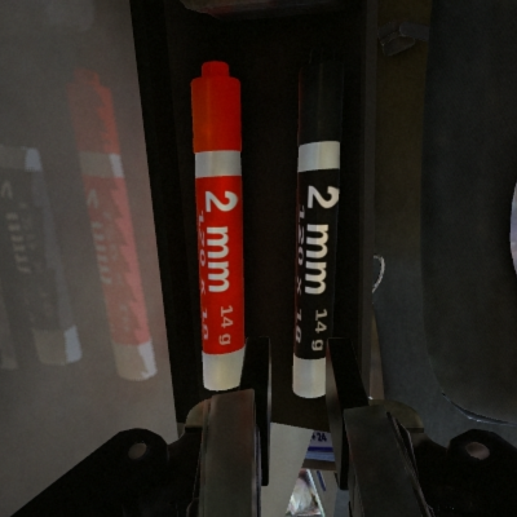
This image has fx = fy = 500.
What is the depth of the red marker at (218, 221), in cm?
18.5
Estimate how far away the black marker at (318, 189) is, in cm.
17.3
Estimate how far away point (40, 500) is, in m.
0.089
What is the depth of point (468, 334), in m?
0.331
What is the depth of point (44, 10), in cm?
12.9
